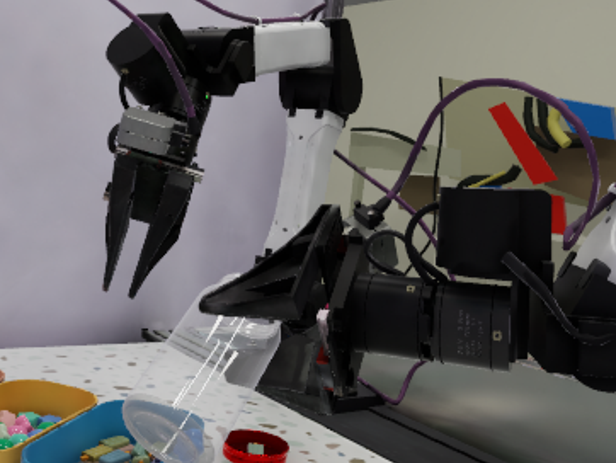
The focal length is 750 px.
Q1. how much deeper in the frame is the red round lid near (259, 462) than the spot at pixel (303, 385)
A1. around 150 mm

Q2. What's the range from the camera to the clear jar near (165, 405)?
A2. around 483 mm

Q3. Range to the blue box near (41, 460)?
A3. around 596 mm

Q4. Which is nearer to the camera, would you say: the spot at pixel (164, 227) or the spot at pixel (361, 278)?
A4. the spot at pixel (361, 278)

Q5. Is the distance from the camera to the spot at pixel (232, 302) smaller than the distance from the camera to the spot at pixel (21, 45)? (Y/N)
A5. Y

